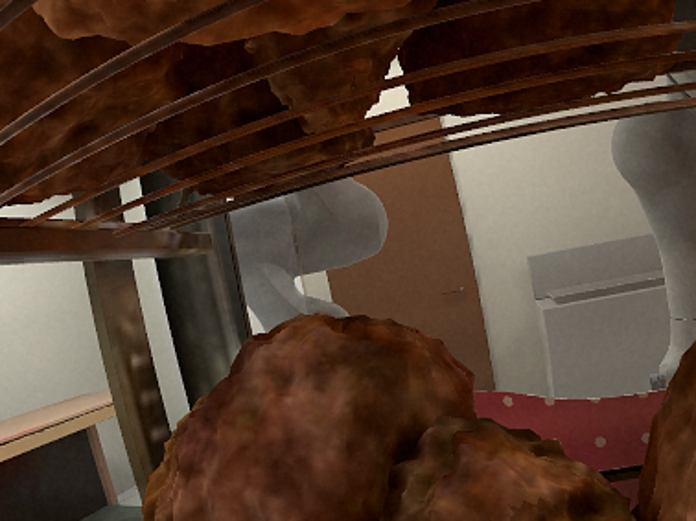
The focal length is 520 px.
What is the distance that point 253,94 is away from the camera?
0.459 feet

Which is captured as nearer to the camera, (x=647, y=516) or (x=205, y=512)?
(x=647, y=516)

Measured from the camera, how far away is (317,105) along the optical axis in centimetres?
10.5

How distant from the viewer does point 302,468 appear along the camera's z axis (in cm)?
11.2

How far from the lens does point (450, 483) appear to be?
10.1 cm

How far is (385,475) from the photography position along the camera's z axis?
11.7 cm

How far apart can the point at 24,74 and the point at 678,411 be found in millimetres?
154

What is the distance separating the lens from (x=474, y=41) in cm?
11.8

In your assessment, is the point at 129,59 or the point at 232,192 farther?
the point at 232,192

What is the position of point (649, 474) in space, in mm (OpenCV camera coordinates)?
(63, 42, 89)

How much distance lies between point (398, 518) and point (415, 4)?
115mm

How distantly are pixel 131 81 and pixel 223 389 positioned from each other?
3.18 inches

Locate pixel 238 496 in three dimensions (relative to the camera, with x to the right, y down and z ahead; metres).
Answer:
(-0.026, 0.056, 0.114)

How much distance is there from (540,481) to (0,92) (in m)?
0.141

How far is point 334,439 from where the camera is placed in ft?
0.366

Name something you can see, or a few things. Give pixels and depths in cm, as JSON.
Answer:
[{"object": "wire rack", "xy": [168, 35], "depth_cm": 6.3}]

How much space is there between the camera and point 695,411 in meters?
0.081

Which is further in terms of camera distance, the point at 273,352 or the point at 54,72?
the point at 273,352
